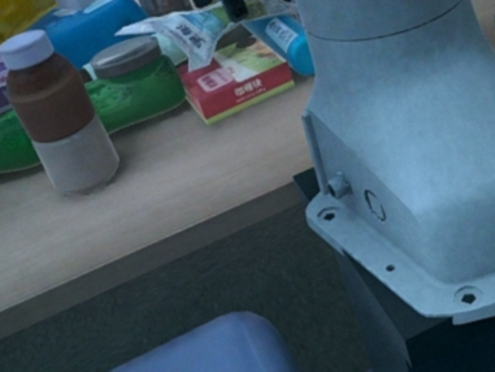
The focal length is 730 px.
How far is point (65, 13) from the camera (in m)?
0.88
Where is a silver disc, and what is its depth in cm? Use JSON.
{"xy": [139, 50], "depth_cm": 72.6}
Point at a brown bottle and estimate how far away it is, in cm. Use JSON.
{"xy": [51, 83], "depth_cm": 62.1}
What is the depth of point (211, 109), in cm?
72.3
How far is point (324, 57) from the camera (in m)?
0.46
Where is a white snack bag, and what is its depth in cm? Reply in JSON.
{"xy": [202, 25], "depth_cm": 77.8}
